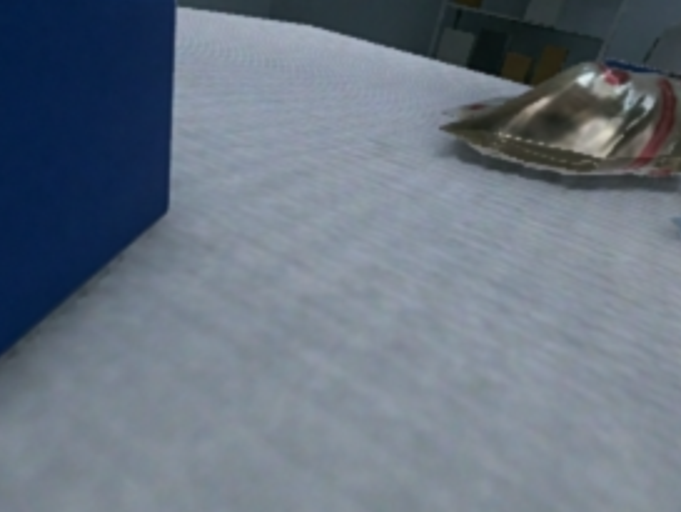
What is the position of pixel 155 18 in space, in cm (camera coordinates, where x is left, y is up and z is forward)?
(2.5, 3.2, 6.2)

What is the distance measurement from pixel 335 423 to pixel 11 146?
4.3cm

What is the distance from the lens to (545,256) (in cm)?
10.8

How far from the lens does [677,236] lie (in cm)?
14.6

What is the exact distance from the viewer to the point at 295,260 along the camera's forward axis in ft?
0.266

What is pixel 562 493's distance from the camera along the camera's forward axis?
1.98 inches

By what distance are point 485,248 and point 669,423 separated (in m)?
0.049

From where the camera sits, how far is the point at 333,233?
0.094m

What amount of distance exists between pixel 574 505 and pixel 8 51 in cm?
7.0

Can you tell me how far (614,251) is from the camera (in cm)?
12.2

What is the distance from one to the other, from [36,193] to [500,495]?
0.058 metres

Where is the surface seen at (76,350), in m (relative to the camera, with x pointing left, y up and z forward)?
(0.031, -0.011, 0.052)

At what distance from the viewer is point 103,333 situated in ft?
0.183

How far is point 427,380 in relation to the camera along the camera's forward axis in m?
0.061

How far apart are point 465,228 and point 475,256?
1.4 cm

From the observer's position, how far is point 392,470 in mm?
48

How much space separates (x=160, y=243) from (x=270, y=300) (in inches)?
0.89

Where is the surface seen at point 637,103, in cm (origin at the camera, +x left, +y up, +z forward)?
(-12.2, 6.2, 19.0)
